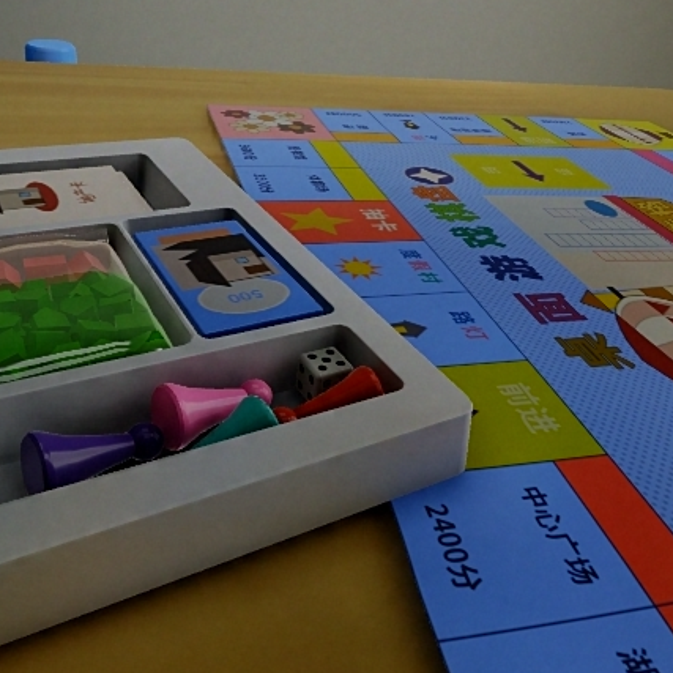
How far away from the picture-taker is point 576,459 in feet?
0.537

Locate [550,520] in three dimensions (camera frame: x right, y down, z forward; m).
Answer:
(0.043, 0.037, 0.147)

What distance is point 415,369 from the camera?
0.158 m

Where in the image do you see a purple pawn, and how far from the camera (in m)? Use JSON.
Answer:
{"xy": [41, 470], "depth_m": 0.127}

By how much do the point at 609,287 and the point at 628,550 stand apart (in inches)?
4.66

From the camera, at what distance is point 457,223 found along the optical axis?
0.273 metres

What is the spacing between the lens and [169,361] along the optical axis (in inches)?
5.97

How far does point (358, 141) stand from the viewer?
349 mm

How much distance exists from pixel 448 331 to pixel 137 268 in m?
0.088

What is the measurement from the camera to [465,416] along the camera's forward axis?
0.483ft

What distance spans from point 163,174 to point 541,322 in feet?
0.437

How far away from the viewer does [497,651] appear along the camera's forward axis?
121 millimetres

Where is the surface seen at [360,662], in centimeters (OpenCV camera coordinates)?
(0.4, 5.2, 12.0)

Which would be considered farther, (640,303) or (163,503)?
(640,303)

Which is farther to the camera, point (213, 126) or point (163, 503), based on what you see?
point (213, 126)

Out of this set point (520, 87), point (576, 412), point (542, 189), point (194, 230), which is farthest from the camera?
point (520, 87)

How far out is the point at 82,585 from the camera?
11.6cm
